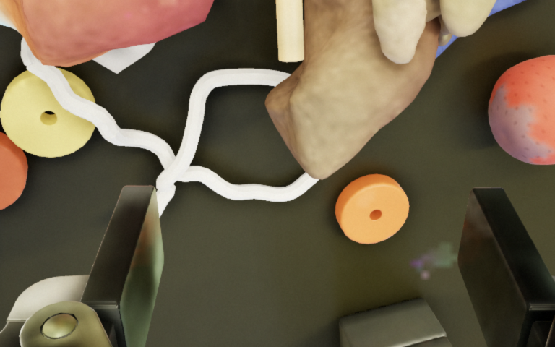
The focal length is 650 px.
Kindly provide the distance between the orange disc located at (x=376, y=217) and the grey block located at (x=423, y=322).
Approximately 7.3 cm.
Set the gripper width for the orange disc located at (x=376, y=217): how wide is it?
My estimate is 3.5 cm.
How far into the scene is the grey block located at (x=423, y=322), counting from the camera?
Approximately 34.8 cm.
